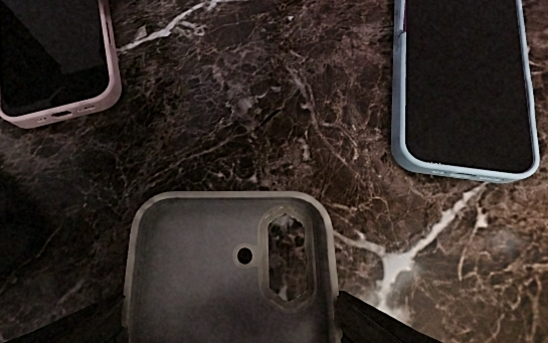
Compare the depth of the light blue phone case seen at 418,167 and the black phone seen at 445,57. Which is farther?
The black phone.

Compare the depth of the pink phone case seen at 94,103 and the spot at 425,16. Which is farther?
The spot at 425,16.

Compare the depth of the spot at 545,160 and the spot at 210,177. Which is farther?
The spot at 545,160.

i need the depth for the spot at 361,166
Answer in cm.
About 15.9 centimetres.

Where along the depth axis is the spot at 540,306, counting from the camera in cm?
About 14.3 centimetres.

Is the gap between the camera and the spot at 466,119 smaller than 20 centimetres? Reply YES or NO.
YES.

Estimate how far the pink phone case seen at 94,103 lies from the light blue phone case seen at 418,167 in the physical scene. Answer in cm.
About 19.8 centimetres.

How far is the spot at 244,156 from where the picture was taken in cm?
About 15.3 centimetres.

